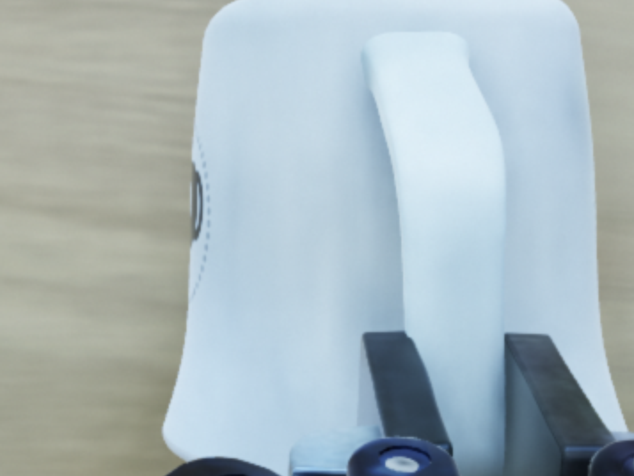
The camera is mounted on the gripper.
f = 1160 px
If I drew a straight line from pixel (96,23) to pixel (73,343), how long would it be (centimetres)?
Straight line: 8.2 centimeters.
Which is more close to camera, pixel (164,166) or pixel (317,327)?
That would be pixel (317,327).
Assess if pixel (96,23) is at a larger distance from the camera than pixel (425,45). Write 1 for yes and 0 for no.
1
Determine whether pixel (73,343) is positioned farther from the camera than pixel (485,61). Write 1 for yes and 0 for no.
1
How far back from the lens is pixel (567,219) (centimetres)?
Depth: 21.3 centimeters.
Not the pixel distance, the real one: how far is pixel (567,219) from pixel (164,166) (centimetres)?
Straight line: 11.8 centimeters.
